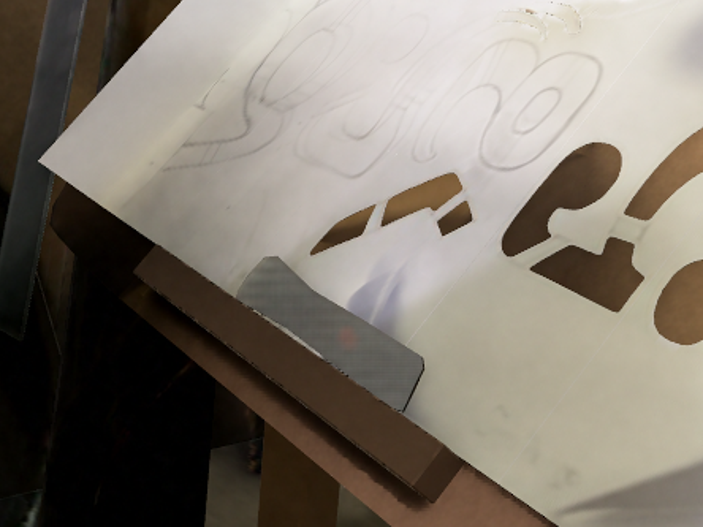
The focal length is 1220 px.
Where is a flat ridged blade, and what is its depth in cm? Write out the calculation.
Pixel: (368, 364)
Opposite edges: (319, 352), (348, 311)
Apparent size = sqrt((348 - 319)^2 + (352 - 311)^2) = 50 px
Actual size: about 2.6 cm
Distance = focal length * actual size / apparent size = 1220 * 2.6 / 50 = 63.4 cm
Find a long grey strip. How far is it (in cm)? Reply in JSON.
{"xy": [45, 106], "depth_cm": 97.0}
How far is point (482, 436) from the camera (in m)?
0.535
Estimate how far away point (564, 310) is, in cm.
55.2
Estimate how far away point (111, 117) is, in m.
0.927
